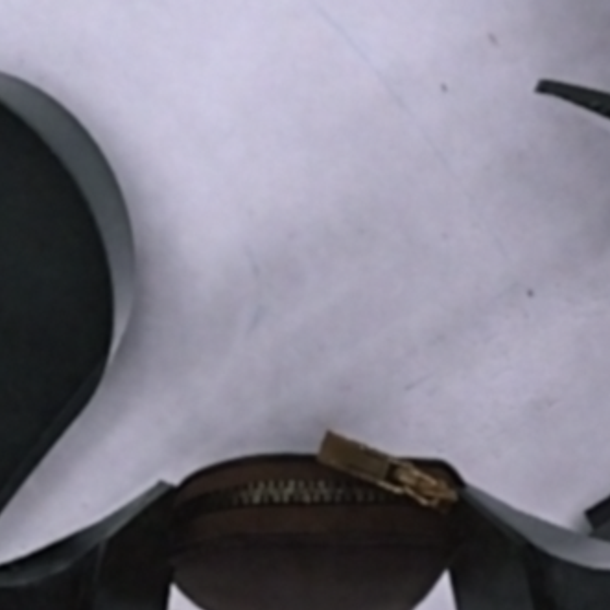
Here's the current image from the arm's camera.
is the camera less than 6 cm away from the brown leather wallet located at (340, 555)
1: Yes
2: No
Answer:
2
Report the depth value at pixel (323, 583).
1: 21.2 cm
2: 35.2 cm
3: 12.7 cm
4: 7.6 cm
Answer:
3
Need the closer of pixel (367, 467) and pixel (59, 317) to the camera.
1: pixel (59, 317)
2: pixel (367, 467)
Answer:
2
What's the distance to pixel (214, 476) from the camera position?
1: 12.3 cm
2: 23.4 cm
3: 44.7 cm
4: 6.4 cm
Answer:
1
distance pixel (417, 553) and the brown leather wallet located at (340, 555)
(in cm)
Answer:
2.0 cm
